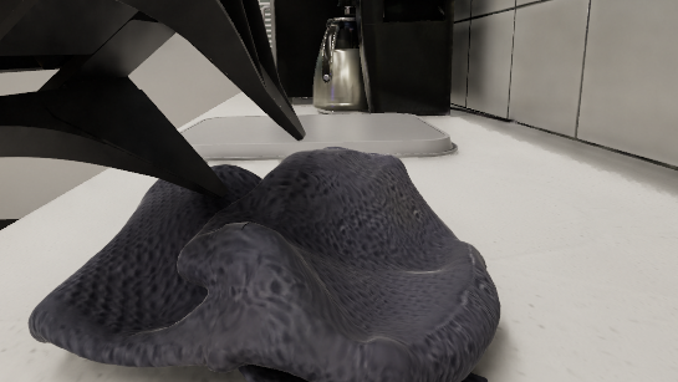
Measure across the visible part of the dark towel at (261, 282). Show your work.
Physical size: about 18.0 cm
Edge pixels: (63, 282), (493, 282)
Size in pixels = 493 - 63 = 430 px
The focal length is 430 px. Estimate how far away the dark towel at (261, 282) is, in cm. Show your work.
Distance = focal length * physical size / size in pixels = 430 * 18.0 / 430 = 18.0 cm
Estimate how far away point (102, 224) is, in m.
0.342
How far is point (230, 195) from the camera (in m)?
0.225
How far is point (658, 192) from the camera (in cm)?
37.9
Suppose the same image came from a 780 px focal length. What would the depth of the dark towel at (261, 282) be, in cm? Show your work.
Distance = focal length * physical size / size in pixels = 780 * 18.0 / 430 = 32.7 cm
